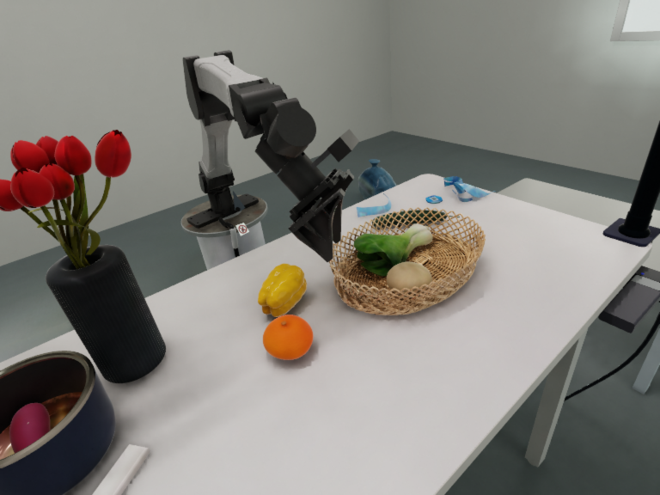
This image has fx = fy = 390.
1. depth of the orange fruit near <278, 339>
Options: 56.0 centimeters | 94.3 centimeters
56.0 centimeters
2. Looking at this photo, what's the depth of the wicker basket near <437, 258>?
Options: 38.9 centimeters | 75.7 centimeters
75.7 centimeters
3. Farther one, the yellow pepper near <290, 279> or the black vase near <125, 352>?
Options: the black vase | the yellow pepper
the yellow pepper
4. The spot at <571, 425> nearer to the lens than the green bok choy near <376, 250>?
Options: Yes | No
No
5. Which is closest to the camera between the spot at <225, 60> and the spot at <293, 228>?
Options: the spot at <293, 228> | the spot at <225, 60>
the spot at <293, 228>
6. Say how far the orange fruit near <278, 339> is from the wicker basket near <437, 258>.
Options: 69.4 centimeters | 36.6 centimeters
36.6 centimeters
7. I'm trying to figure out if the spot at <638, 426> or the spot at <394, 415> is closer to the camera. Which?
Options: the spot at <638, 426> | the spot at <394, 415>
the spot at <394, 415>
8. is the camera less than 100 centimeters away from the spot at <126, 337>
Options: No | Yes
Yes
